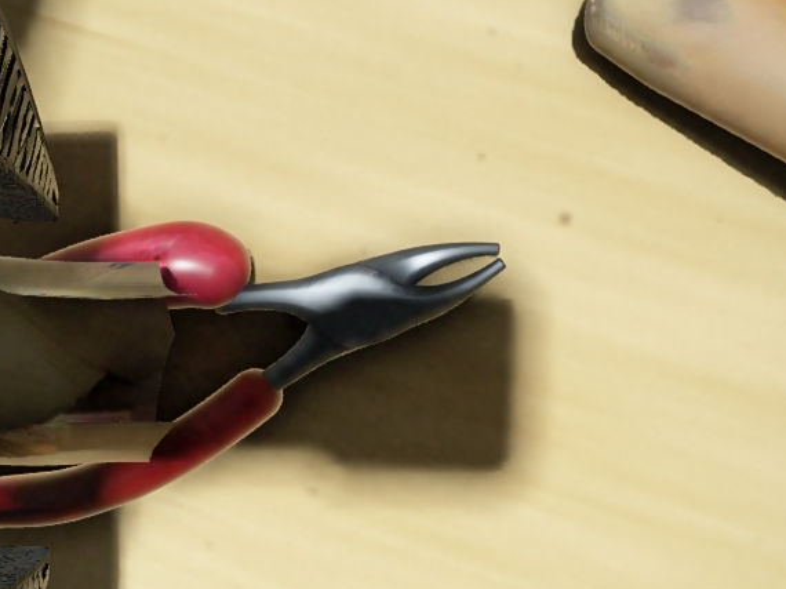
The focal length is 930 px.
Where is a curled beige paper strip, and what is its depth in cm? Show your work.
Pixel: (64, 362)
Endpoints: (63, 464), (71, 262)
Span in pixels = √((71 − 63)² + (464 − 262)²) = 202 px
True span ≈ 4.3 cm
Depth = focal length × true span ÷ span in pixels = 930 × 4.3 ÷ 202 = 19.8 cm
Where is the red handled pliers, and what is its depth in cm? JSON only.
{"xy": [213, 255], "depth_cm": 21.2}
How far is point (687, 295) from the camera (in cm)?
22.0
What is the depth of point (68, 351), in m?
0.22
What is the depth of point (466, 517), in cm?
23.1
